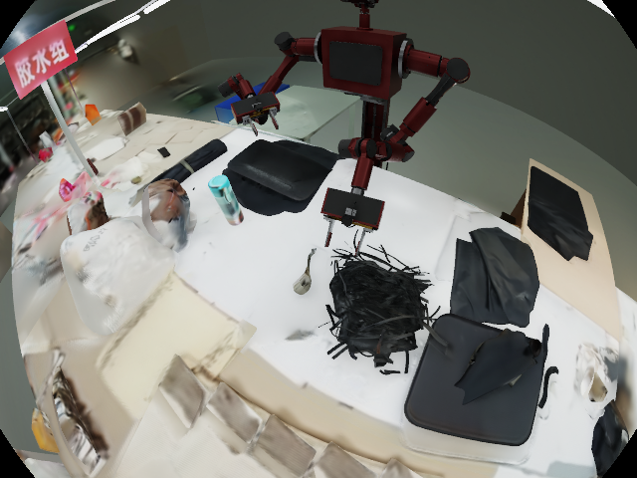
### For this image, determine the depth of the plastic bag seen at (136,269).
approx. 0.728 m

### Camera-to-spot at pixel (296,189) range?
approx. 1.041 m

### Depth estimate for the beige sheet seen at (216,333), please.
approx. 0.698 m

